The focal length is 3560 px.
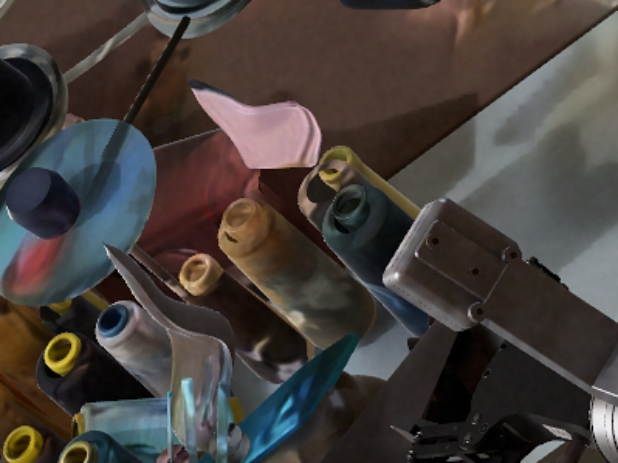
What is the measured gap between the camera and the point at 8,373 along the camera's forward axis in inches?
85.55

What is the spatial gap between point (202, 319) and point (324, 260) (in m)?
0.33

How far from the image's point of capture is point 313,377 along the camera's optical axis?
5.951 feet

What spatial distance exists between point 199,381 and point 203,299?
278 millimetres

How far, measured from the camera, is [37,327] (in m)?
2.17

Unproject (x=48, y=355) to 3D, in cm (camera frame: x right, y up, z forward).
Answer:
(-15.6, -7.4, 213.5)

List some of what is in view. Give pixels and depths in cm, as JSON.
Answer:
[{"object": "tan thread cone", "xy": [281, 250], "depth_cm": 207.8}]

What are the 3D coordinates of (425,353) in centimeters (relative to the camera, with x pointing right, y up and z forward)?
(5.8, -6.1, 178.7)

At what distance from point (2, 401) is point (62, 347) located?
0.160ft

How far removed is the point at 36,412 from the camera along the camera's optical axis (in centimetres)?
216.7

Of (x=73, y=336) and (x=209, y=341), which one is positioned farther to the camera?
(x=73, y=336)

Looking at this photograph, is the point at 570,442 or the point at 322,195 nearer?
the point at 570,442

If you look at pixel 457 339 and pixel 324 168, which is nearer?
pixel 457 339

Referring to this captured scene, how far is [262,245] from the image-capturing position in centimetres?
206.9

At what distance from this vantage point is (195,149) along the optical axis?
7.083 ft

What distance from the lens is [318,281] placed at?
2103 mm

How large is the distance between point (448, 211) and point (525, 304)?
0.168 ft

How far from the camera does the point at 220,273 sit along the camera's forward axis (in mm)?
2102
